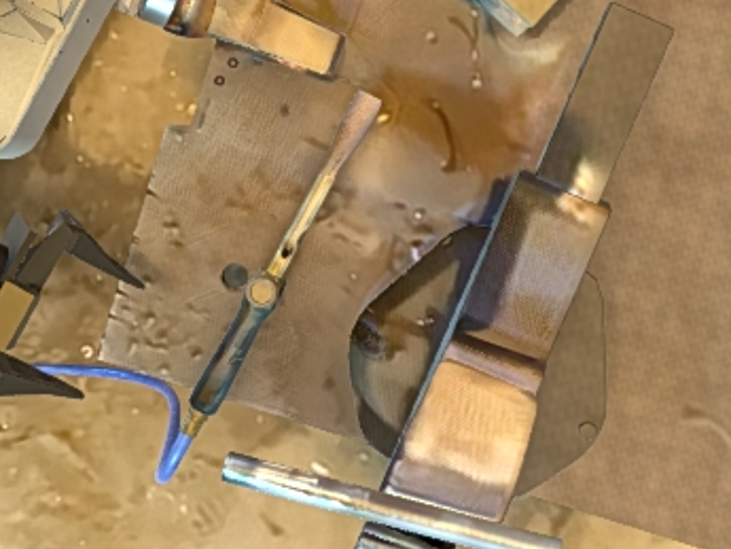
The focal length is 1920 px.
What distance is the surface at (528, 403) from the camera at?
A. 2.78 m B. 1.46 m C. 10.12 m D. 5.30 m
B

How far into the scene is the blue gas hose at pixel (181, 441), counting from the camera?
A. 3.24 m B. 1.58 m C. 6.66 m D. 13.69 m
B

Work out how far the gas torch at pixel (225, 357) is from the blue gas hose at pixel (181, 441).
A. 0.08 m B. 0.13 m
A

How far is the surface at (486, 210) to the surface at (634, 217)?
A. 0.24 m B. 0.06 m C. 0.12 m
C

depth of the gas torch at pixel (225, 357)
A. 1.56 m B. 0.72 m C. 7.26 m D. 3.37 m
A

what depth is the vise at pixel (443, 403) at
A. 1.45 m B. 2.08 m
A

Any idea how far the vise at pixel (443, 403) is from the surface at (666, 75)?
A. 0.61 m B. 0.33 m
B

